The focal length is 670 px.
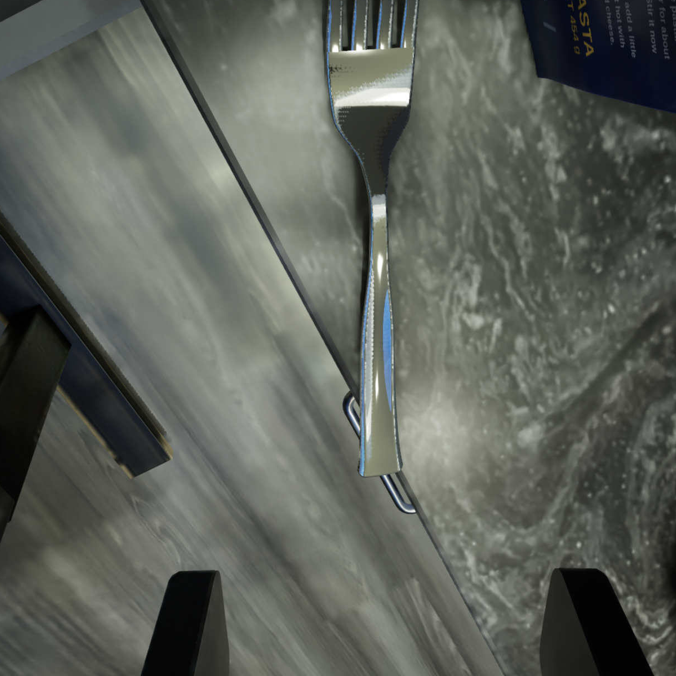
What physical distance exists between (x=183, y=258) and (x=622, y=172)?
3.117 ft

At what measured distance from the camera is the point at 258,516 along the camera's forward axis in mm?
1363

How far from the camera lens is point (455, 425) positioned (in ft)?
0.825

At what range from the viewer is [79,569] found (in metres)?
1.343

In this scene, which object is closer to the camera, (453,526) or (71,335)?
(453,526)

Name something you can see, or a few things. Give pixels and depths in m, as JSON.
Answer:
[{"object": "silver fork", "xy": [357, 112], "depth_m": 0.192}]

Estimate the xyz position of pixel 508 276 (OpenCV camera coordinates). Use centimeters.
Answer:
(5.8, -2.1, 22.7)

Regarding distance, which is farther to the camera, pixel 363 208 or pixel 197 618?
pixel 363 208

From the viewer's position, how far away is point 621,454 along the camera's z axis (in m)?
0.273

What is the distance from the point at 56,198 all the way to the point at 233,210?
0.266 meters

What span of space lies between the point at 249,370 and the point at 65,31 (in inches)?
38.99

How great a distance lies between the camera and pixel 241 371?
121.0 centimetres

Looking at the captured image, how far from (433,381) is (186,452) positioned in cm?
109.1

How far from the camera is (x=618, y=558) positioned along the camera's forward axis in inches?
11.83

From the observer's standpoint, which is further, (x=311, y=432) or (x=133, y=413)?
(x=311, y=432)

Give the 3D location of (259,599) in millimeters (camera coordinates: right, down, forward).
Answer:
(-171, 570, 1465)

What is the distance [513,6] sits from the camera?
18.9 centimetres

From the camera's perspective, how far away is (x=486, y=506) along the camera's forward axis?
10.72 inches
